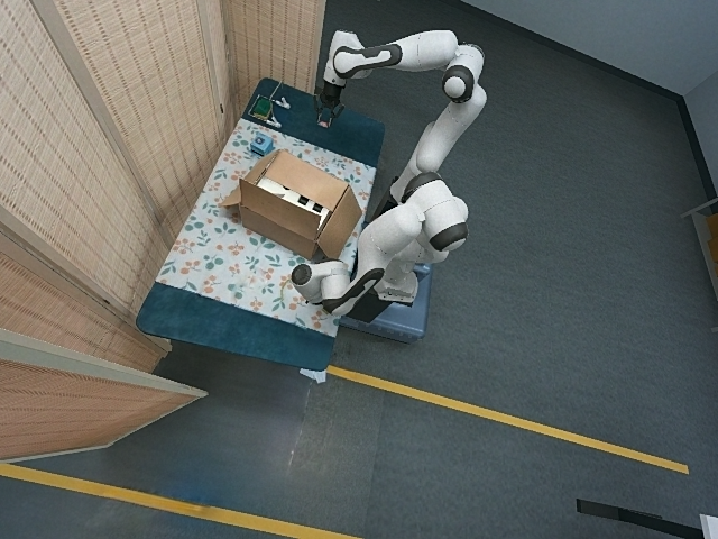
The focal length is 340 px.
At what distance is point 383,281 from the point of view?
140.8cm

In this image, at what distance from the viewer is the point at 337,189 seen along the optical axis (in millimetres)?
1428

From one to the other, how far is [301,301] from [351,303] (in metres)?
0.414

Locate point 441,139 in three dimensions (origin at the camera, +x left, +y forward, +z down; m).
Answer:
(-0.319, 1.318, -0.502)

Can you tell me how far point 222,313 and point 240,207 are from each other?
411 millimetres

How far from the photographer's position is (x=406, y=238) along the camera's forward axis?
85.3 centimetres

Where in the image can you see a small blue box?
(258,149)

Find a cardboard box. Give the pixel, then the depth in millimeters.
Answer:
(302, 227), 1255 millimeters

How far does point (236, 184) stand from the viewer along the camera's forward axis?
1.515 m

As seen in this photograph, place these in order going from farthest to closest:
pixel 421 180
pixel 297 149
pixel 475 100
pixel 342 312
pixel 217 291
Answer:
pixel 297 149, pixel 217 291, pixel 475 100, pixel 342 312, pixel 421 180

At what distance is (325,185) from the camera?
1.422m

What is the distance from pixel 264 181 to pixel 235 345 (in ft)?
2.128

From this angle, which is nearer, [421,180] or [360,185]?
[421,180]

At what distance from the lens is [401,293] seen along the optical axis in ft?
4.791

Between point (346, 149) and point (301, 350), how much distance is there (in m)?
1.041

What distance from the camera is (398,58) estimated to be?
1129 mm

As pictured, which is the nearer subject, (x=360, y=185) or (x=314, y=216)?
(x=314, y=216)

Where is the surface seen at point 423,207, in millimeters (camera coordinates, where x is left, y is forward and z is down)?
(-163, 859, -157)

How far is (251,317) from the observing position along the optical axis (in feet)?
4.303
